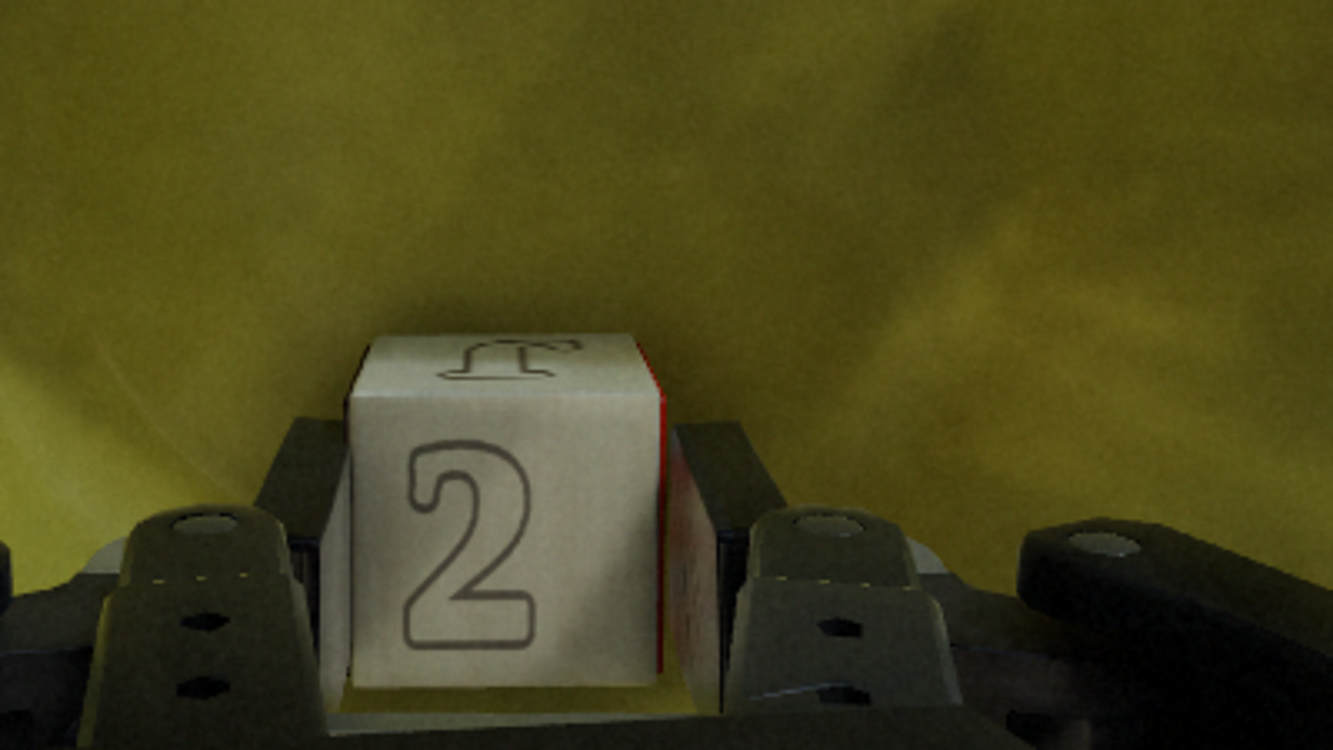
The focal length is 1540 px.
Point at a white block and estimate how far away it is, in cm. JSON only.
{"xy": [501, 438], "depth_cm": 14.9}
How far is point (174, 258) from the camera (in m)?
0.178
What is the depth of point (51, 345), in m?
0.178
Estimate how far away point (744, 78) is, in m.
0.177
